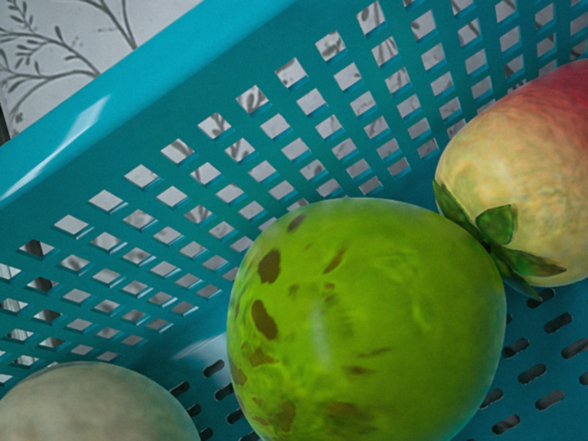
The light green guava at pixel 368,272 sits 14.7 cm from the camera.
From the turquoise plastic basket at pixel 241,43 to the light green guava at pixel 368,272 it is 5.7 cm.
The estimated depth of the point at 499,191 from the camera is 16.2 cm.
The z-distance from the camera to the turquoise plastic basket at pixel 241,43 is 12.9 cm.
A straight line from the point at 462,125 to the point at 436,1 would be 8.1 cm long.
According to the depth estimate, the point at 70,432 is 17.1 cm from the camera.
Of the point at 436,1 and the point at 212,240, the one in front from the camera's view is the point at 436,1.
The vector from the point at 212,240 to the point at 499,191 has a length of 8.1 cm.
